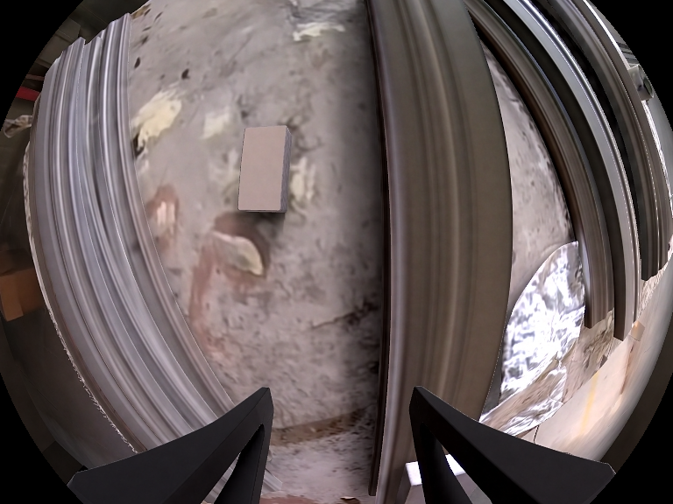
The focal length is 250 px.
Find the depth of the spot at (131, 416).
A: 6.6 cm B: 13.3 cm
B: 13.3 cm
Are the camera and the small rectangular block at (272, 178) separated by more than 6 cm?
A: Yes B: No
A: Yes
Checking: how far is the long brown moulding at (598, 262) from my camera right now?
A: 73.2 cm B: 15.8 cm C: 34.0 cm D: 157.7 cm
B: 15.8 cm
